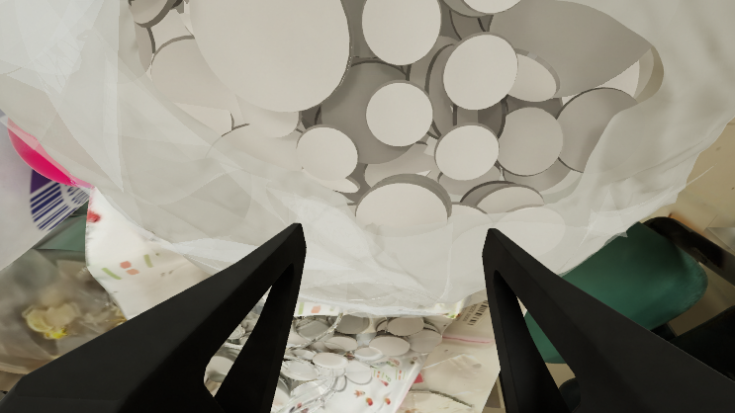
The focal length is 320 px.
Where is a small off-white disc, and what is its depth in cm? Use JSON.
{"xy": [468, 71], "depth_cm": 12.6}
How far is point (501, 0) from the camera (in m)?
0.111
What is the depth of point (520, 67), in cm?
13.6
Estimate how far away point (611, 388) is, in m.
0.052
